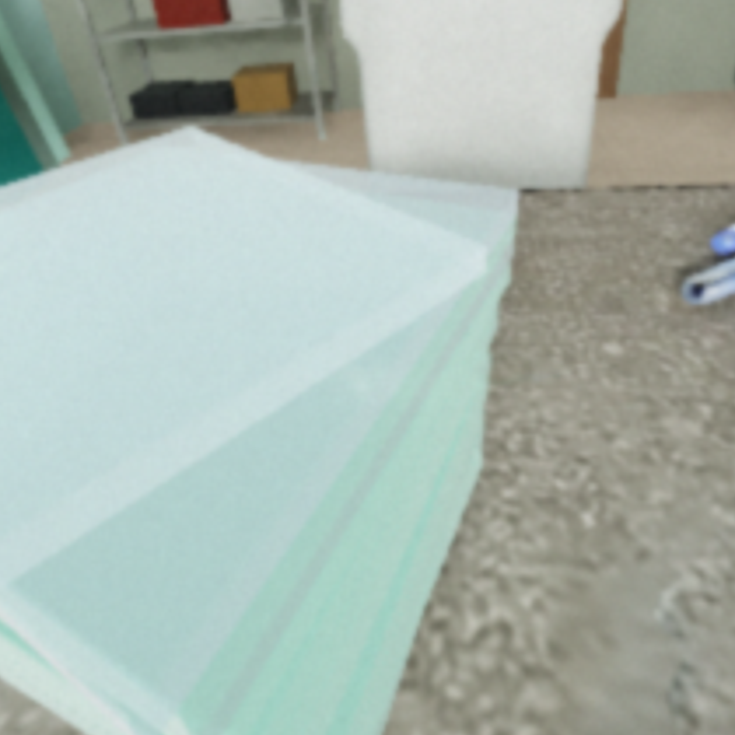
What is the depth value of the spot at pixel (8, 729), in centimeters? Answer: 14.7 centimeters.
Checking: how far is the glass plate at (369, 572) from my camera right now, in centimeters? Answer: 8.7 centimeters.
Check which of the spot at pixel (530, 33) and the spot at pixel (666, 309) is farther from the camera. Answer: The spot at pixel (530, 33).
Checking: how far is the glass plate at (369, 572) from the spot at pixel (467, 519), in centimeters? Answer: 9.1 centimeters.
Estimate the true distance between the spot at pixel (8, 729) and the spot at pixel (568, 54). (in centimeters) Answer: 41.2 centimeters.
